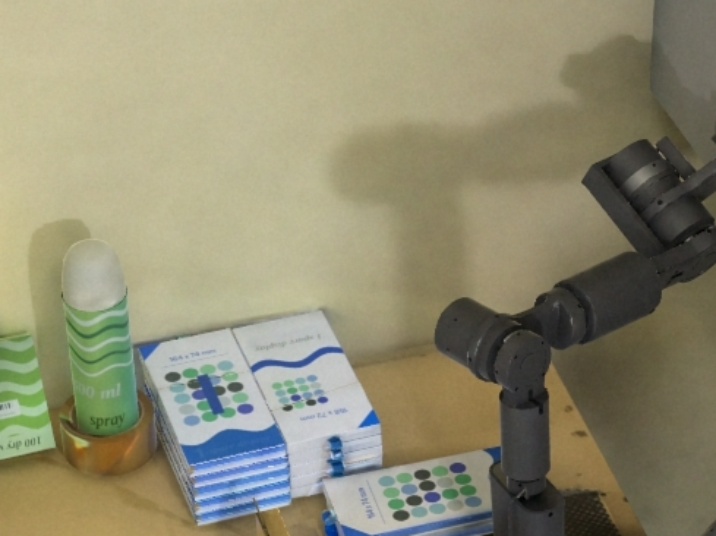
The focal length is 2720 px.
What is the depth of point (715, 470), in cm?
335.2
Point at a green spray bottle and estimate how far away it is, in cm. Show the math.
Location: (95, 358)
Endpoints: (70, 364), (133, 358)
Apparent size = √((133 - 70)² + (364 - 358)²) = 63 px
Actual size ≈ 6.6 cm
Depth = focal length · actual size / apparent size = 2720 · 6.6 / 63 = 285.0 cm
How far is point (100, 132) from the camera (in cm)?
280.5
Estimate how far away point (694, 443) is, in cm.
331.2
